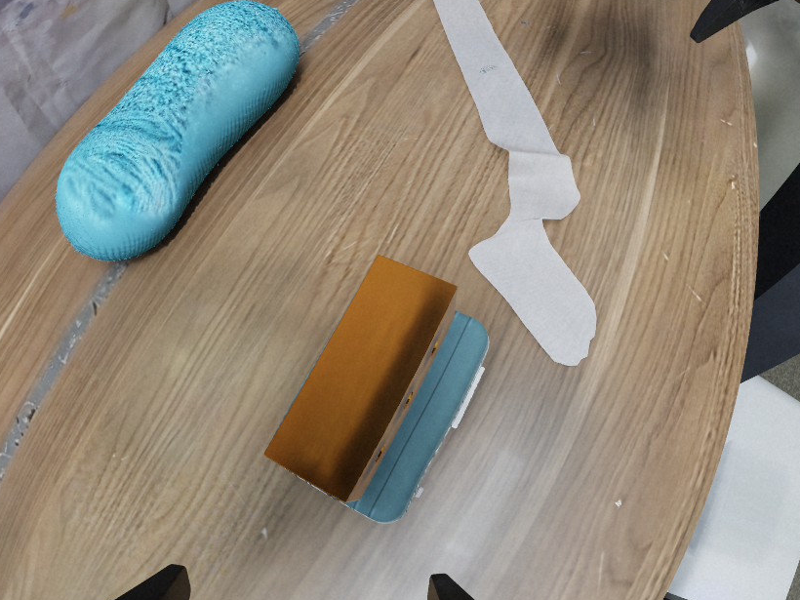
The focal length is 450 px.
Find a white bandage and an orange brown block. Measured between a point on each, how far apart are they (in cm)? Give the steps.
White bandage: at (524, 130), depth ≈ 32.5 cm
Orange brown block: at (381, 364), depth ≈ 18.4 cm
Gap in the image plane ≈ 20.1 cm
Depth gap = 32.5 - 18.4 = 14.1 cm
Total distance = √(gap in the image plane² + depth gap²) = √(20.1² + 14.1²) = 24.6 cm
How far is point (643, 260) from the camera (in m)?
0.263
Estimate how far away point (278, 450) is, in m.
0.176
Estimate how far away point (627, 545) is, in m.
0.191
